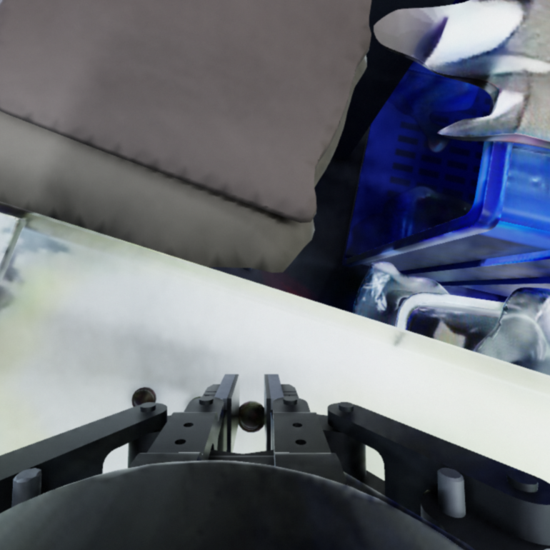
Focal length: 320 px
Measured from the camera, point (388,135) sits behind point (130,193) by 660 millimetres.
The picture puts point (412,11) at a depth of 356 millimetres.
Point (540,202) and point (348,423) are 422 millimetres apart.
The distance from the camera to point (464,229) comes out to 395 millimetres.
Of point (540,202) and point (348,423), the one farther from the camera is point (540,202).
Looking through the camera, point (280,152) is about 296 millimetres away.
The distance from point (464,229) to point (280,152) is 250 millimetres.
